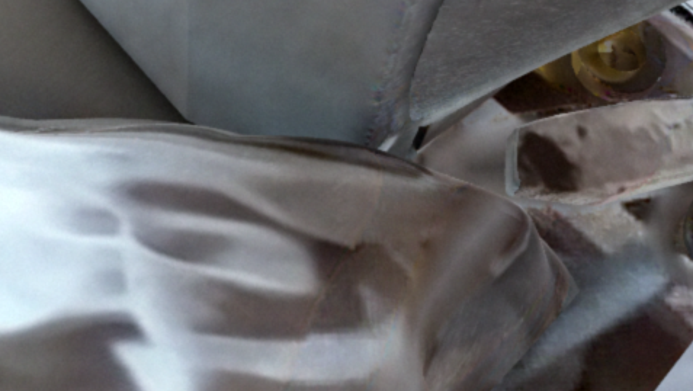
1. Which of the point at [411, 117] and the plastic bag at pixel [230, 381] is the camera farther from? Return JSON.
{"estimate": "point at [411, 117]"}
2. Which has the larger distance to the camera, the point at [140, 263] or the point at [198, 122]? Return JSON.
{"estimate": "point at [198, 122]"}
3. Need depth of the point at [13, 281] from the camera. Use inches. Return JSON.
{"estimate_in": 14.8}
